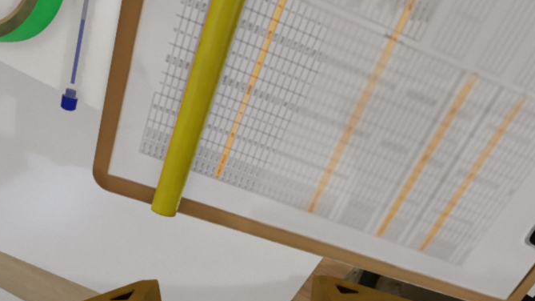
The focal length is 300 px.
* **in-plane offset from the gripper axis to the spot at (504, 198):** Right: 17.4 cm, then down: 2.5 cm.
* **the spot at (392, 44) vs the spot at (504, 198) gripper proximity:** The spot at (392, 44).
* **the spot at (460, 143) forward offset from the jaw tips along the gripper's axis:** 10.2 cm.
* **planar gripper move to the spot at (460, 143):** Right: 13.8 cm, then up: 1.0 cm.
